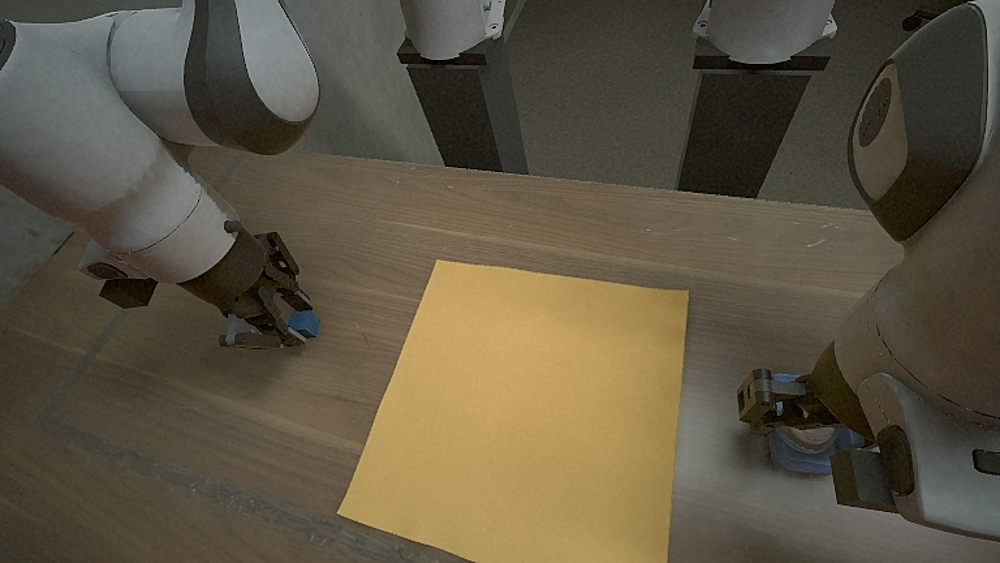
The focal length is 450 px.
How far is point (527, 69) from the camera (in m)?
2.153
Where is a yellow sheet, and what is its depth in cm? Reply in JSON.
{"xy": [583, 452], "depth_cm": 42.4}
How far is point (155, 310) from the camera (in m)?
0.620
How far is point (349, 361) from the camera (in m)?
0.523
